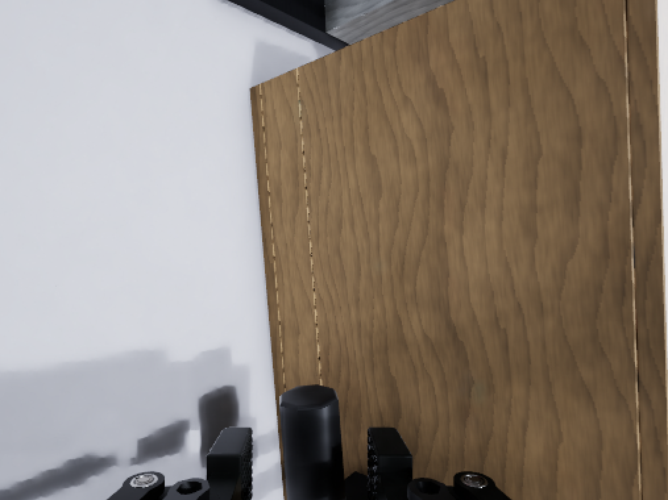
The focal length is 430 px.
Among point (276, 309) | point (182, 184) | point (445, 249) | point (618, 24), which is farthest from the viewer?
point (276, 309)

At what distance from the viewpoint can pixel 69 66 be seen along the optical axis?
0.11 metres

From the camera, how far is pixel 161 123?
0.13 meters

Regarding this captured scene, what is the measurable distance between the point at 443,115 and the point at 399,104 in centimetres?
1.3

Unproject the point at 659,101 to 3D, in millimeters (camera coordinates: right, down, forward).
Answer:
(61, -28, 85)

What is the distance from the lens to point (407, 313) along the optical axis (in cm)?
12.2

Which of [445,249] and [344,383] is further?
[344,383]

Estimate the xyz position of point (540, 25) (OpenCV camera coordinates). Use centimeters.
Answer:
(4.4, -4.8, 9.6)

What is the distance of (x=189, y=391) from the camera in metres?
0.13

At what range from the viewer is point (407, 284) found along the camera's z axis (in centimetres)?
12.1

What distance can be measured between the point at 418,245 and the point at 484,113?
0.118 feet

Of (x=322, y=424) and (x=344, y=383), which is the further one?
(x=344, y=383)

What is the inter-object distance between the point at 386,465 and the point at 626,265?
0.213ft

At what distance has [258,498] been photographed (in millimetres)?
155

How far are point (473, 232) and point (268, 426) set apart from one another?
0.10 meters

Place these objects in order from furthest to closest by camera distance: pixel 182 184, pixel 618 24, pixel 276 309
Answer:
pixel 276 309, pixel 182 184, pixel 618 24

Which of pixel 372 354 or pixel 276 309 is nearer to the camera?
pixel 372 354

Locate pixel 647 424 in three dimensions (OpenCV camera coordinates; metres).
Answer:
(0.063, 0.035, 0.090)

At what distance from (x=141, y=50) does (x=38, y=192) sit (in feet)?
0.17

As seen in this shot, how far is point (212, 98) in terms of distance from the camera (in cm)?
14.4

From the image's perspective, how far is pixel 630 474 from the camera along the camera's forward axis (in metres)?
0.09

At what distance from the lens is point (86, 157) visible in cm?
11.2

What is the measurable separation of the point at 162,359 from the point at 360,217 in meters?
0.07
